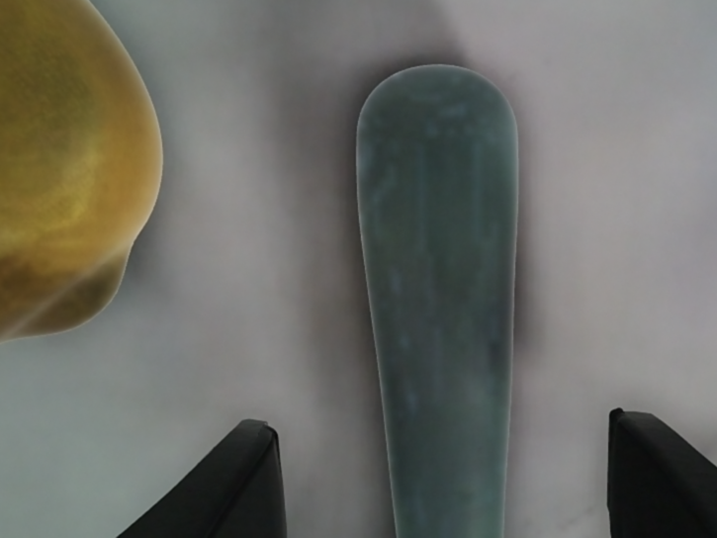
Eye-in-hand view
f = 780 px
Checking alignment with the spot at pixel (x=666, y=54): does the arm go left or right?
Right!
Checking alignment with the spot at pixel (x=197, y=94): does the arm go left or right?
Left!
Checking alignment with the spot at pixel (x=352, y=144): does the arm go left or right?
Left!
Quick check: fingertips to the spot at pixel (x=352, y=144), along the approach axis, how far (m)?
Approx. 0.025m.
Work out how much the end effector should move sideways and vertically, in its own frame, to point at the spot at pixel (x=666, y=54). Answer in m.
The gripper should go 0.035m to the right and 0.062m up.
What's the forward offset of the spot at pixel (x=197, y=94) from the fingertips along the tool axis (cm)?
2.8cm or so.
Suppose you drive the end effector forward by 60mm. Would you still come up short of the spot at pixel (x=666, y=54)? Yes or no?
no
